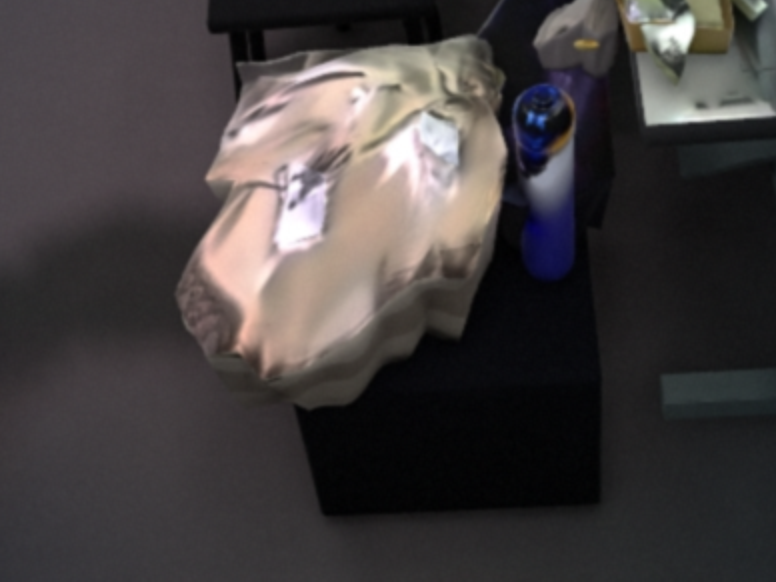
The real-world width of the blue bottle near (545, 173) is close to 0.07 m.
